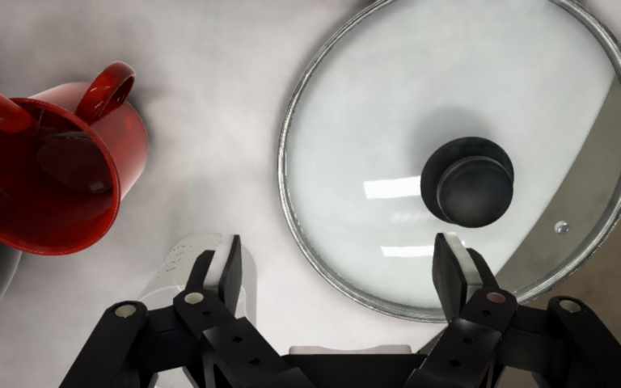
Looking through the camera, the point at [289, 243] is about 15.5 in away.
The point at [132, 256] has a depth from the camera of 15.7 in.
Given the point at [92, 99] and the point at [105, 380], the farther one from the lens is the point at [92, 99].
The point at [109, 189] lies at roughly 14.7 in from the camera.
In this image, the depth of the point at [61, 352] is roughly 16.9 in.
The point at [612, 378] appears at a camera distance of 4.8 in.
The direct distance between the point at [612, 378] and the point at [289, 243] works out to 11.2 in.
